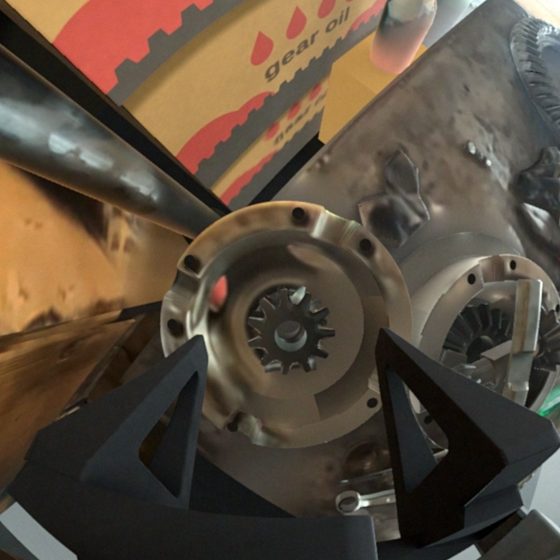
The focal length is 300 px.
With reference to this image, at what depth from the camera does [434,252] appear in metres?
0.23

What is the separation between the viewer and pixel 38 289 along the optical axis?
0.785 ft

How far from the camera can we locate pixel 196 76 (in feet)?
1.00

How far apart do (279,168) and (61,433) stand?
37.93 inches

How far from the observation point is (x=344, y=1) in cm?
36.2

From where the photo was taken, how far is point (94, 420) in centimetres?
5.4

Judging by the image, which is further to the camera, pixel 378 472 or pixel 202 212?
pixel 202 212

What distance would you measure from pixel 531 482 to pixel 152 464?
3.454 feet

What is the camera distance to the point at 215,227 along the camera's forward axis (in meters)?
0.18

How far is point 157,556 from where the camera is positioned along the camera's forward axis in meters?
0.03

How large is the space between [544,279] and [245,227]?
9.54 inches

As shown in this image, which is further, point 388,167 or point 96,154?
point 96,154

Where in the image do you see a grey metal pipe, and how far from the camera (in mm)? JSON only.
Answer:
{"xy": [58, 144], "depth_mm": 247}

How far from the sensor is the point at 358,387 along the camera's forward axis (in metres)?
0.19

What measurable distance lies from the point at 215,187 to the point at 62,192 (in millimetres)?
337

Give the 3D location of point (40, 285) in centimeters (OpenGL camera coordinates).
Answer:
(-25.2, -0.7, -24.6)

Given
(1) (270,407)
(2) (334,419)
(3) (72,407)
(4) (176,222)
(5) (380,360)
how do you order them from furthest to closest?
(4) (176,222), (3) (72,407), (1) (270,407), (2) (334,419), (5) (380,360)

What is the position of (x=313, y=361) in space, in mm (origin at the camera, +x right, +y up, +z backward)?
(25, -61, -216)

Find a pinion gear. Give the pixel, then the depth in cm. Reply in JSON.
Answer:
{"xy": [283, 314], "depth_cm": 19.4}

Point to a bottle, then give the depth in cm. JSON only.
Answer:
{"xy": [410, 19], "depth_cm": 34.4}
